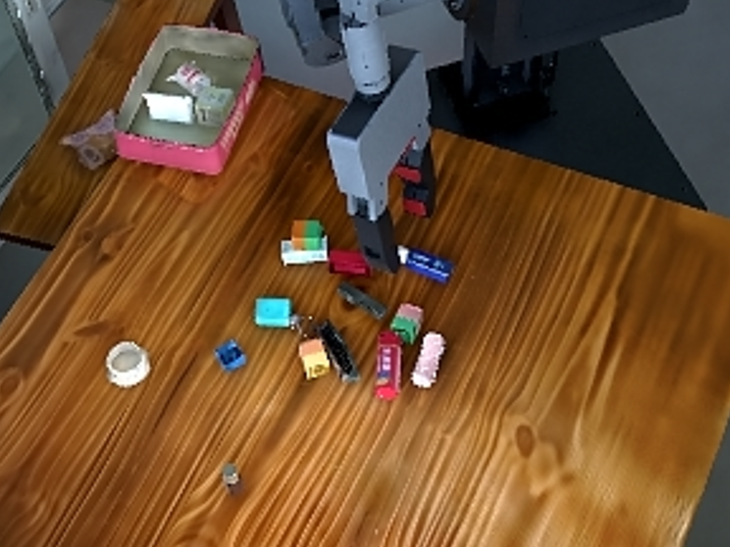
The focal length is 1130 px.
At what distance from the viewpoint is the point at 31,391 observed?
1.595 meters

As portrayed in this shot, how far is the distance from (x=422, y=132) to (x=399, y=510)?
19.96 inches

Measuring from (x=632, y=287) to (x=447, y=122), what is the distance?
2.415 ft

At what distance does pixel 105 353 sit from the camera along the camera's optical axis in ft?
5.340

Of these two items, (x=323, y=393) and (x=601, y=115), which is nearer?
(x=323, y=393)

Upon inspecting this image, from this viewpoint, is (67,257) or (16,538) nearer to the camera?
(16,538)

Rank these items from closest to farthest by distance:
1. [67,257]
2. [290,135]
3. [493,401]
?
1. [493,401]
2. [67,257]
3. [290,135]

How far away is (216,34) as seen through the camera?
191.2 centimetres

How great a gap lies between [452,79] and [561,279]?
2.552 feet

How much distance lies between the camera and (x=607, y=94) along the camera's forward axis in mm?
2319

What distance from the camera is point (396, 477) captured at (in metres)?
1.509

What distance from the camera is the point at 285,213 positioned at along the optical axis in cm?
176.0

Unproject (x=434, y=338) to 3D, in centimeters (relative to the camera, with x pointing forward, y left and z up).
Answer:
(159.6, -9.5, -9.1)

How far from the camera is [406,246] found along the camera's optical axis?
1718mm

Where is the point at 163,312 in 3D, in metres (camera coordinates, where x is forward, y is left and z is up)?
(1.664, 0.300, -0.058)

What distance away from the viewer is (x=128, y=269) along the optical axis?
1.710 metres

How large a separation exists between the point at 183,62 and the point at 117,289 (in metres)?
0.468
